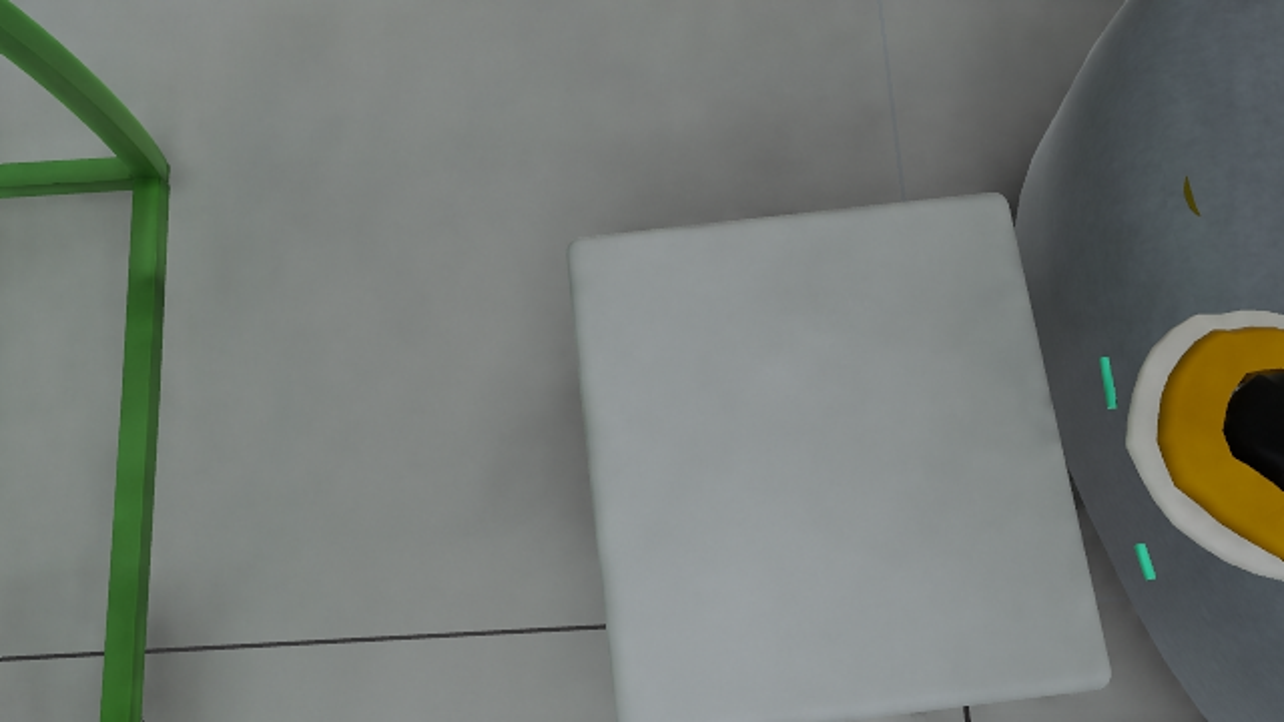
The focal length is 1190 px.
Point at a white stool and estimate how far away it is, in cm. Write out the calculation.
Pixel: (789, 400)
Opposite edges: (592, 492), (1061, 440)
Span in pixels = √((1061 - 592)² + (492 - 440)²) = 472 px
True span ≈ 22.7 cm
Distance = focal length × true span / span in pixels = 1190 × 22.7 / 472 = 57.2 cm
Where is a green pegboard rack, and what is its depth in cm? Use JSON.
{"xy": [131, 522], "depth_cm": 72.9}
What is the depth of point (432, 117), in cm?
82.4
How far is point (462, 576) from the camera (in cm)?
73.8
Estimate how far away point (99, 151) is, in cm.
81.7
